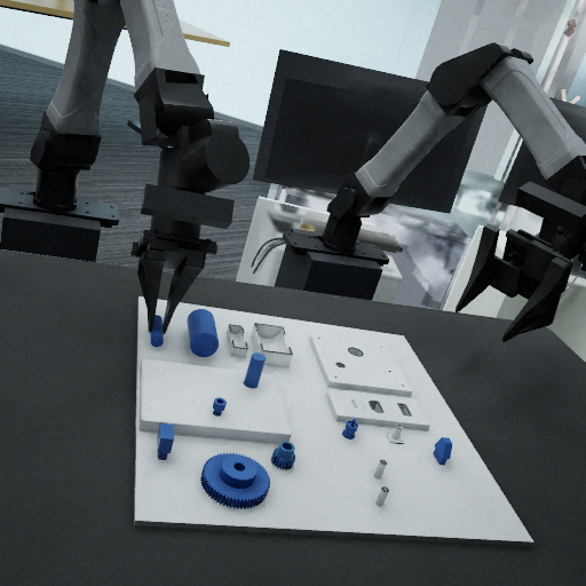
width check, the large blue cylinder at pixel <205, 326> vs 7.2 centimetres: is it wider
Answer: No.
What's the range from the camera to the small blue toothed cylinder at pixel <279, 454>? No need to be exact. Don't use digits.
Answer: Sixty-five centimetres.
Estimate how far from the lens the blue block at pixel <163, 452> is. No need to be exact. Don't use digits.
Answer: Sixty-one centimetres.
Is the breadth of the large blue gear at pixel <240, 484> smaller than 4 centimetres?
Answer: No.
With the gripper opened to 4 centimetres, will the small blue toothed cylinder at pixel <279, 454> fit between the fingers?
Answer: Yes.
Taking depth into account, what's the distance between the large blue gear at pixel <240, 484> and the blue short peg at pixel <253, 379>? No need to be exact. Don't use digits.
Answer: Sixteen centimetres.
